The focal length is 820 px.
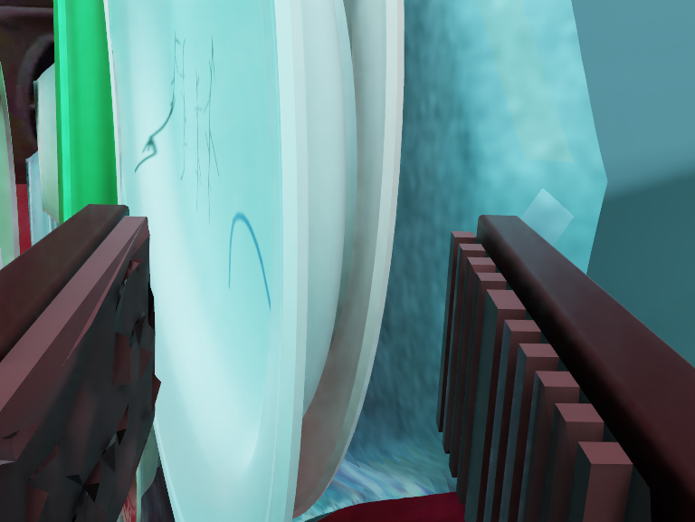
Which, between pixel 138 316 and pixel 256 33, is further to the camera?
pixel 256 33

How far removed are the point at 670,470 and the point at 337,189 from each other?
0.269 feet

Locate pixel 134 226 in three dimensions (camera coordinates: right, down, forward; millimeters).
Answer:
(-19, -3, 72)

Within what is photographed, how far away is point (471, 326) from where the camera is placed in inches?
2.68

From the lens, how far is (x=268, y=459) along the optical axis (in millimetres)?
102

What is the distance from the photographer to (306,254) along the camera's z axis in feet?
0.269

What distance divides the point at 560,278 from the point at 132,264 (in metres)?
0.034

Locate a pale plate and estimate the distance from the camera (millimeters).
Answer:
(114, 101), 308 millimeters

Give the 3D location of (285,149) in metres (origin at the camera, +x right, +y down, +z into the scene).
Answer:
(-0.006, -0.011, 0.079)

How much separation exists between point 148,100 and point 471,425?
9.82 inches

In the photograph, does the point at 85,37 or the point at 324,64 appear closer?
the point at 324,64

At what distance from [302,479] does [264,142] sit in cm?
6.8

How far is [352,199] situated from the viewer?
0.128 meters

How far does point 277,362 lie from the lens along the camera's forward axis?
0.299 ft

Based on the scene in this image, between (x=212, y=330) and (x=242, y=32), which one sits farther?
(x=212, y=330)

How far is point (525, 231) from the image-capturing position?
0.073 m

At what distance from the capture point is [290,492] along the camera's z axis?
93mm

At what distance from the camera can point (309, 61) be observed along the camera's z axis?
108mm
